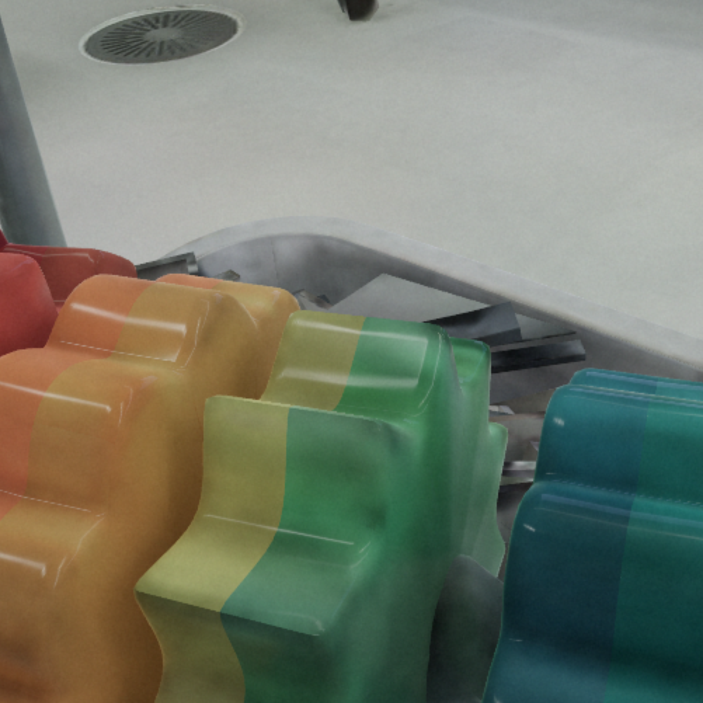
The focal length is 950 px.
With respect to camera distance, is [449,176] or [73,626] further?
[449,176]

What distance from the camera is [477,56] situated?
1236 millimetres

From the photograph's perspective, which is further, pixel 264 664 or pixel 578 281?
pixel 578 281

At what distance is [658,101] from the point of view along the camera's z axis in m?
1.085

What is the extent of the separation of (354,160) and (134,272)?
833 millimetres

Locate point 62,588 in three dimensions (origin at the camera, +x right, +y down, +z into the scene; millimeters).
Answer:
(-41, 34, 137)

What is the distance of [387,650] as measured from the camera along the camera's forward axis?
0.147m

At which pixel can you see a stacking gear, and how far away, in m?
[289, 512], 0.144 m

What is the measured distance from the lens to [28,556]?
13.9 cm

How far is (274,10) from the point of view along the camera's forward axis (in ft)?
4.759

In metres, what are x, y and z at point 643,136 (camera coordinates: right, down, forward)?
(0.314, -0.231, 1.017)

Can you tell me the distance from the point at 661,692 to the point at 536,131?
3.230 feet

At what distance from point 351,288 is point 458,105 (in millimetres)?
799

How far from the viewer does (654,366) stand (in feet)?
0.972

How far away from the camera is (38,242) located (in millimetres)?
423

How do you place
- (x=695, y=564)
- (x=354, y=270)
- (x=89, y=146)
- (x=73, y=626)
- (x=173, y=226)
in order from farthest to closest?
(x=89, y=146) → (x=173, y=226) → (x=354, y=270) → (x=73, y=626) → (x=695, y=564)

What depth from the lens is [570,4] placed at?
1.370m

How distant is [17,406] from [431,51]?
47.20 inches
